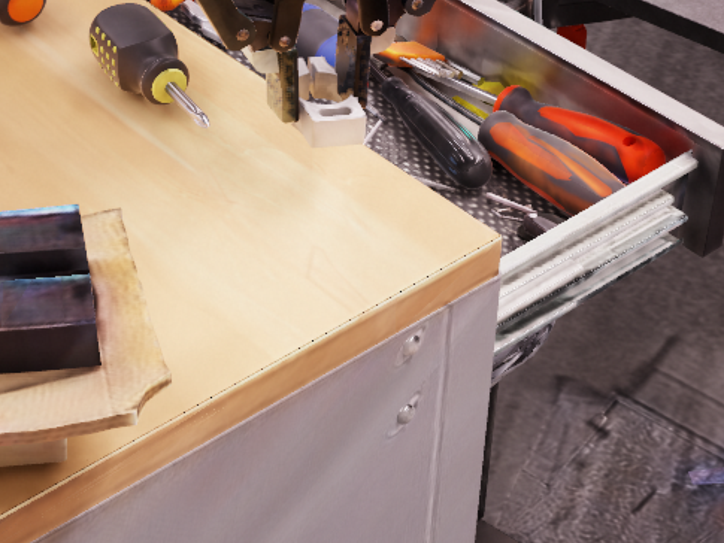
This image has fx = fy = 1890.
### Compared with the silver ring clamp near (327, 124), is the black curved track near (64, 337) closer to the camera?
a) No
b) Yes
b)

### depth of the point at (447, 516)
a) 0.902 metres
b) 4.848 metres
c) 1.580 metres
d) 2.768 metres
a)

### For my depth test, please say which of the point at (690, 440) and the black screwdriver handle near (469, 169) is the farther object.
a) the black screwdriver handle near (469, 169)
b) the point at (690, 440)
b)

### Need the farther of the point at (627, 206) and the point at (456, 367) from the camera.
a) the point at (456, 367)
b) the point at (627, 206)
b)

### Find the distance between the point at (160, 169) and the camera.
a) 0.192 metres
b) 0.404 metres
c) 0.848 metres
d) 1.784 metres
c)

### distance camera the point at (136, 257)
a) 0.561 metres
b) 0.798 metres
b)

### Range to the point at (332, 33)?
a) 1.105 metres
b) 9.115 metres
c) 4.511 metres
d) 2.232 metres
a)

